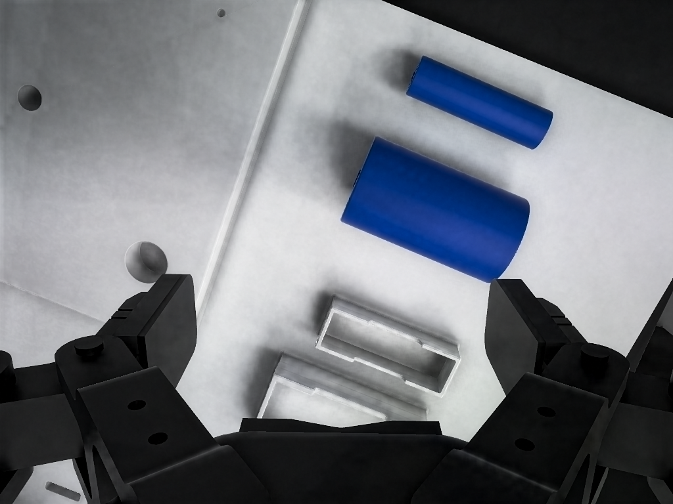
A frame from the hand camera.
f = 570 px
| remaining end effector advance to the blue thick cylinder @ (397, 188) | 0.04 m |
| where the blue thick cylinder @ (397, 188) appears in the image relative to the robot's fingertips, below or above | Above |
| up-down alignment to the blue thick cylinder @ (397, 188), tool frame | Up by 0.02 m |
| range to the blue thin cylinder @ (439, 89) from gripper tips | 0.09 m |
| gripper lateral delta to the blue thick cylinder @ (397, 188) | Right by 0.02 m |
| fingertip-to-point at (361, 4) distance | 0.11 m |
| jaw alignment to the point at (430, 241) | Right by 0.03 m / up by 0.00 m |
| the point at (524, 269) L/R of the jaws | Right |
